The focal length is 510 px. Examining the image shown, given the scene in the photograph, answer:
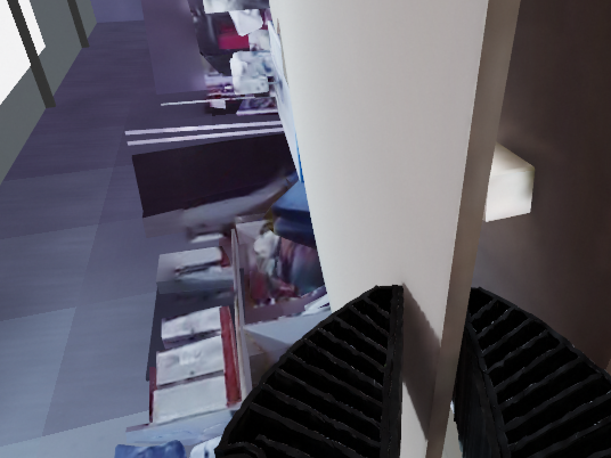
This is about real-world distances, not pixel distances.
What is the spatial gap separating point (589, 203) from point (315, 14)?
0.132 m

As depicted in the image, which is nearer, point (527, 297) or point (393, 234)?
point (393, 234)

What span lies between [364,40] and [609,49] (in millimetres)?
63

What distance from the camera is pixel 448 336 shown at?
8.3cm

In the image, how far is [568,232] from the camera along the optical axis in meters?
0.147

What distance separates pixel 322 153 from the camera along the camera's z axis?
0.248 m

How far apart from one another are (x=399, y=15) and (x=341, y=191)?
0.362 feet

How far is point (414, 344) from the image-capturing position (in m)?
0.103

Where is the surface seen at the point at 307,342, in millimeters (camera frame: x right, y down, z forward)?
(1, 20, 95)

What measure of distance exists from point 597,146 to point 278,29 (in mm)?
564

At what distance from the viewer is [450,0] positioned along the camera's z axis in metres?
0.059

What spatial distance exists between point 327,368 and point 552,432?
38 millimetres

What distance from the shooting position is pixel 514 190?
0.533 ft

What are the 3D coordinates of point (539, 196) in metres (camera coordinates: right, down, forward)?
(0.078, -0.011, 0.160)

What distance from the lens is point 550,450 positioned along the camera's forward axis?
0.228ft

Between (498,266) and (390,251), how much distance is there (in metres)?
0.103

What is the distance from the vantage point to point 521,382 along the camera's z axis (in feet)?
0.272

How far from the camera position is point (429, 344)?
0.091 metres

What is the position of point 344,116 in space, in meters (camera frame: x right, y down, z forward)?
(0.013, -0.035, 0.159)
